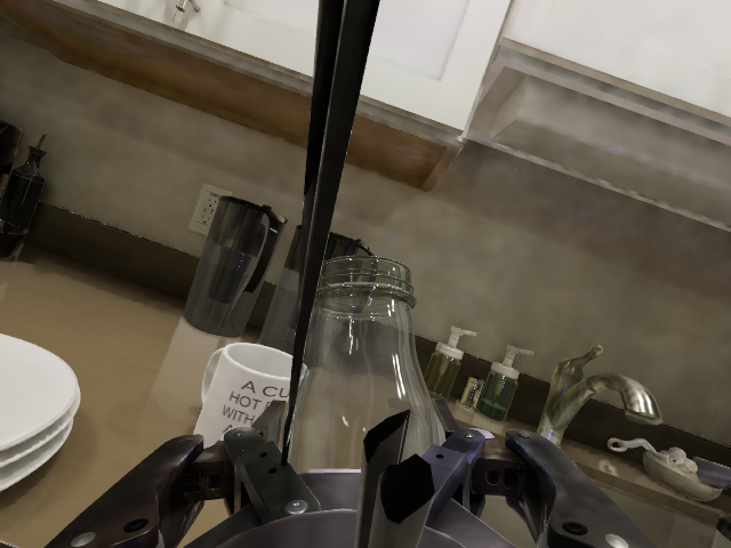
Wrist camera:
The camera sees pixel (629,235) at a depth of 81 centimetres.
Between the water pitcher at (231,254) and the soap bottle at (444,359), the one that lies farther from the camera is the soap bottle.
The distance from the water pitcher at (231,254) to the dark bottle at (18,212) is 57 centimetres.
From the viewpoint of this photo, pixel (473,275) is 82 centimetres away.
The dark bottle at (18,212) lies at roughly 77 centimetres from the camera.
